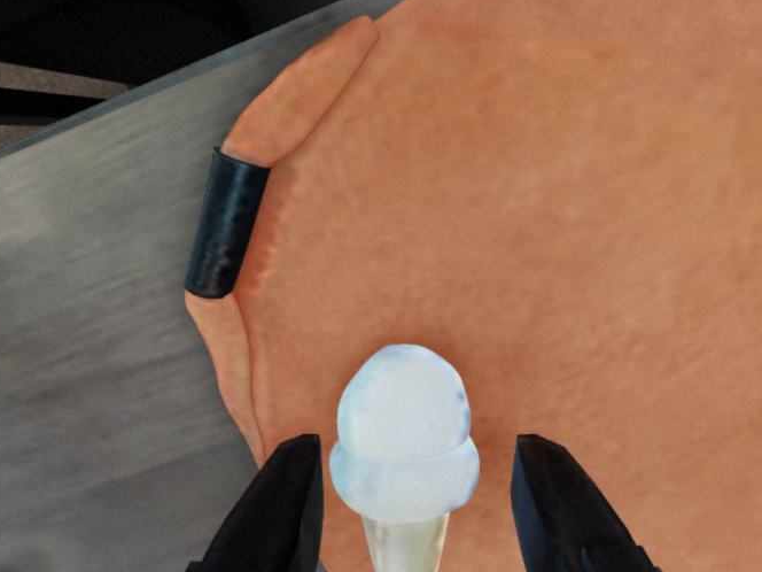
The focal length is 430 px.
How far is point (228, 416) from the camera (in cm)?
14.7
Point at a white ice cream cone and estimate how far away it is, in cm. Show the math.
Position in the image: (409, 393)
Endpoints: (329, 466), (479, 466)
Apparent size = 479 - 329 = 150 px
Real size ≈ 4.0 cm
Depth = focal length × real size / apparent size = 430 × 4.0 / 150 = 11.5 cm
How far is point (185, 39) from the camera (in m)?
0.506
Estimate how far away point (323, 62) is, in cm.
10.5
